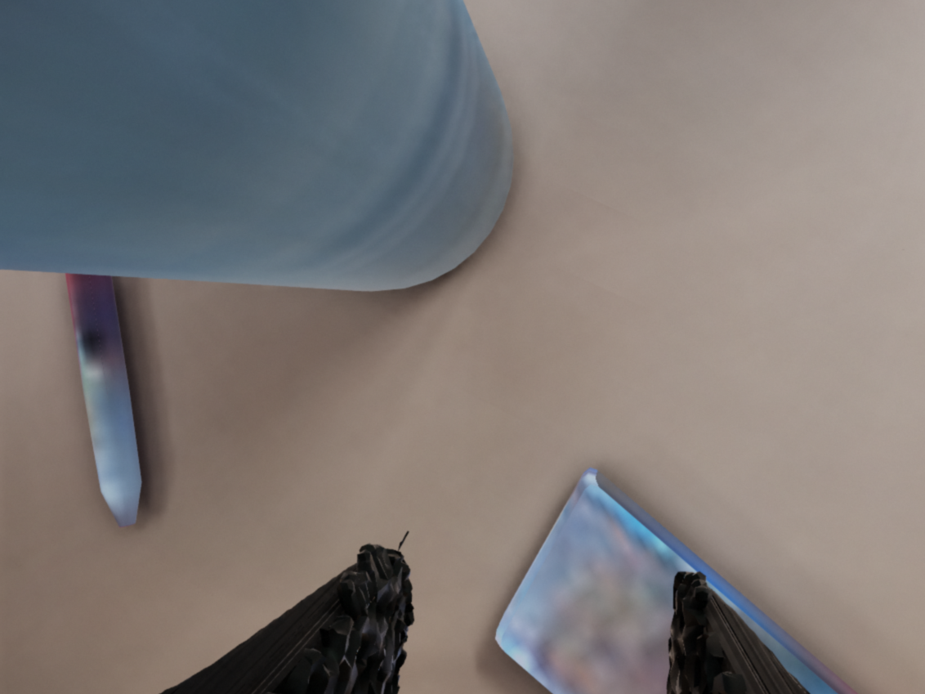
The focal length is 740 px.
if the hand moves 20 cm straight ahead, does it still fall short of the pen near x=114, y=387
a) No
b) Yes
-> a) No
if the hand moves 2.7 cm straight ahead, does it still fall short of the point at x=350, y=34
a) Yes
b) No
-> b) No
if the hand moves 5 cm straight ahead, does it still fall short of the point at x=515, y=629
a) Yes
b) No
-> a) Yes
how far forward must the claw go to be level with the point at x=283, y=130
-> 0.007 m
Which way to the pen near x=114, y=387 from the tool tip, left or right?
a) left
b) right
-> a) left
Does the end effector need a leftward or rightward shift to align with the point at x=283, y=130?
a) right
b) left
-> b) left
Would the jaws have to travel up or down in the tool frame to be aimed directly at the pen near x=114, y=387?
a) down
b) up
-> a) down
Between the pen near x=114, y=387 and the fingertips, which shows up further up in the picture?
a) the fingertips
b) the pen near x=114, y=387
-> b) the pen near x=114, y=387
